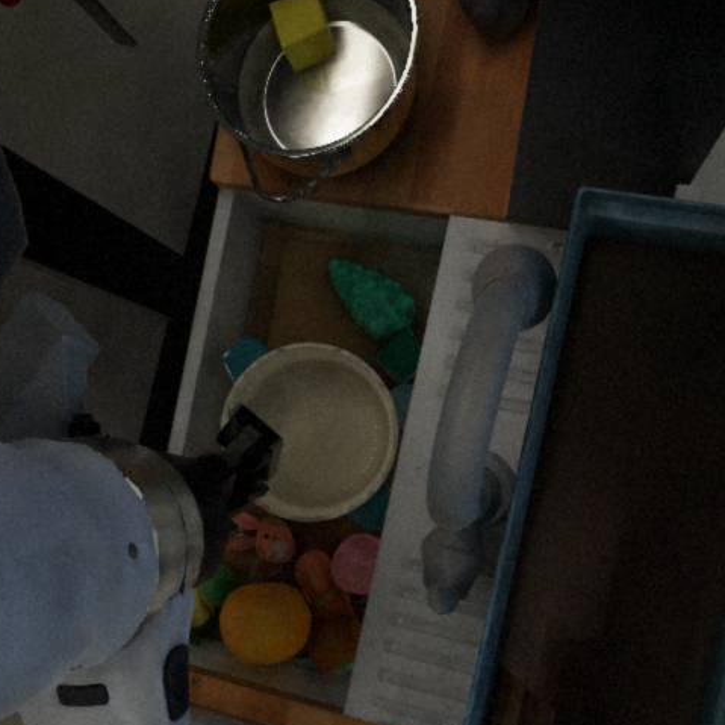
Q: Which of the blue planter near [656, 548] and the silver pot near [356, 118] is the camera farther from?
A: silver pot
Q: I'm wondering whether the yellow rounded toy near [248, 613] is less wide than 20 centimetres. Answer yes or no.
A: yes
Q: Looking at this photo, what's the depth of the tap spout near [510, 292], in cm? Just the number.
A: 26
